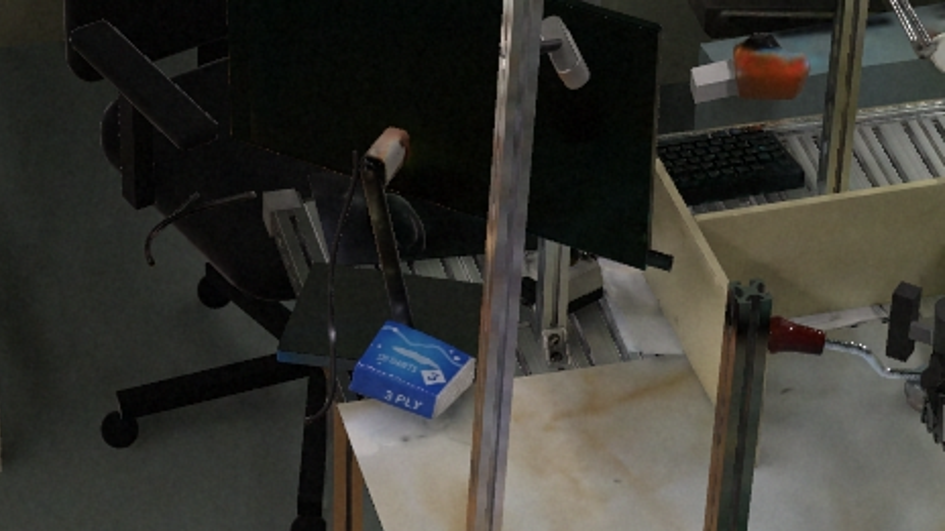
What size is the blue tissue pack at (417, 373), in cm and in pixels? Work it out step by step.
True span ~ 12.0 cm
Opposite edges: (365, 352), (461, 391)
Apparent span = sqrt((461 - 365)**2 + (391 - 352)**2) = 104 px
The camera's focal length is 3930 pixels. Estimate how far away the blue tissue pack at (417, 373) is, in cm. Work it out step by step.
Depth = focal length * true span / apparent span = 3930 * 12.0 / 104 = 453.5 cm
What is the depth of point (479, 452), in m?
3.933
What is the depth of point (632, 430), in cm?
448.8
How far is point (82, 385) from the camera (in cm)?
573.5
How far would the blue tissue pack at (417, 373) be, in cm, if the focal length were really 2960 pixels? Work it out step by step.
Depth = focal length * true span / apparent span = 2960 * 12.0 / 104 = 341.5 cm
